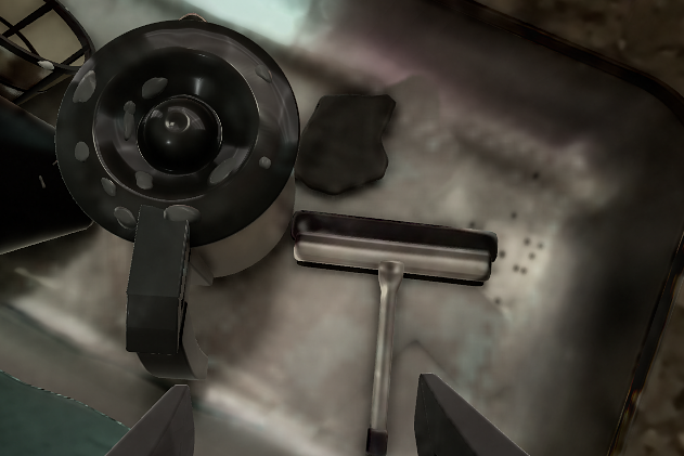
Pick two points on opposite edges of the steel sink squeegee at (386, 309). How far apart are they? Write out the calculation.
Physical span ≈ 16.2 cm
Edge pixels: (370, 454), (396, 221)
Apparent span = √((396 − 370)² + (454 − 221)²) = 234 px
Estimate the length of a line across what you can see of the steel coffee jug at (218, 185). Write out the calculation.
Physical span ≈ 10.7 cm
Edge pixels: (103, 228), (296, 157)
Apparent span = √((296 − 103)² + (228 − 157)²) = 206 px
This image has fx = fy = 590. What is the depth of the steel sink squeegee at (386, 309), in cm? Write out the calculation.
Depth = focal length × physical span / apparent span = 590 × 16.2 / 234 = 40.8 cm
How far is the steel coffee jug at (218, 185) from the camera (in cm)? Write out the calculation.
Depth = focal length × physical span / apparent span = 590 × 10.7 / 206 = 30.6 cm
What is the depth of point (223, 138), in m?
0.326
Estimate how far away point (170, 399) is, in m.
0.105
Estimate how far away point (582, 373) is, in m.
0.359
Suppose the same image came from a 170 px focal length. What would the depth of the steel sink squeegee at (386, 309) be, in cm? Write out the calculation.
Depth = focal length × physical span / apparent span = 170 × 16.2 / 234 = 11.8 cm
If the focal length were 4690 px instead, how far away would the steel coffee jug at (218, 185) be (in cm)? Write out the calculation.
Depth = focal length × physical span / apparent span = 4690 × 10.7 / 206 = 243.6 cm
